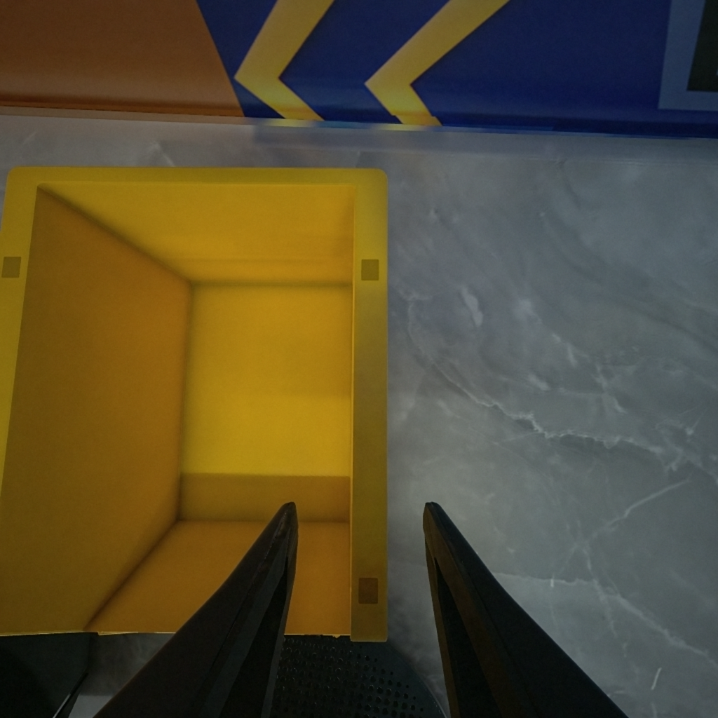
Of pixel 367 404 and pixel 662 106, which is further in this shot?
pixel 662 106

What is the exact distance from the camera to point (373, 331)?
0.082m

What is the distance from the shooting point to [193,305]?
0.529 feet

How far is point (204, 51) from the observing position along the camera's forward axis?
0.525ft

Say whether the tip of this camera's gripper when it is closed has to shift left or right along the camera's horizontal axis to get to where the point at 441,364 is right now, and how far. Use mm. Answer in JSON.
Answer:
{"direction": "right", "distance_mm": 48}

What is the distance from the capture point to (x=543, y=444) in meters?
0.156

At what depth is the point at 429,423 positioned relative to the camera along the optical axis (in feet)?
0.518

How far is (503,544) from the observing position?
152mm

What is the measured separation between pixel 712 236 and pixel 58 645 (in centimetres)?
42.4

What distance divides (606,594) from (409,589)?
0.350 feet

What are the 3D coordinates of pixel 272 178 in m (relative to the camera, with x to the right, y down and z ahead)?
(-0.027, -0.057, 0.087)

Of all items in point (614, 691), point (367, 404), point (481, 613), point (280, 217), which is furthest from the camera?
point (614, 691)

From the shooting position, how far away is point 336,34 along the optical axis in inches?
5.86

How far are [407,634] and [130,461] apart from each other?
0.166 m

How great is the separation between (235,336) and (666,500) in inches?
10.28

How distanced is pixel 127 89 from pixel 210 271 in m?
0.157

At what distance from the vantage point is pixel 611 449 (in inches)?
6.15

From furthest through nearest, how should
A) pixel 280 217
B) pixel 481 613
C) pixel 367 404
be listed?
pixel 280 217 → pixel 367 404 → pixel 481 613

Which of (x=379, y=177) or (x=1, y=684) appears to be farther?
(x=1, y=684)

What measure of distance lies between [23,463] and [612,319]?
27.2 cm

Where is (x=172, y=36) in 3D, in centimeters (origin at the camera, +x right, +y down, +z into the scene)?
(-10.5, -18.1, 15.4)

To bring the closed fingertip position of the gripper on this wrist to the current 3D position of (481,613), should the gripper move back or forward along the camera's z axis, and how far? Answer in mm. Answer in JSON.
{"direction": "back", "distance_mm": 42}

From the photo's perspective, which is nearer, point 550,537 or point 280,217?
point 280,217

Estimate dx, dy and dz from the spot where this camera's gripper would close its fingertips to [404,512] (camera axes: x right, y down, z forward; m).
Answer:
(0.025, 0.031, 0.059)

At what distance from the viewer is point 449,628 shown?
2.87 inches

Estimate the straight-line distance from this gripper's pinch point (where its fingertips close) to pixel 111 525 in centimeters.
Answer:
10.5

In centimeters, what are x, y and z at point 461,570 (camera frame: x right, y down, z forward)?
(2.3, 4.8, 6.2)
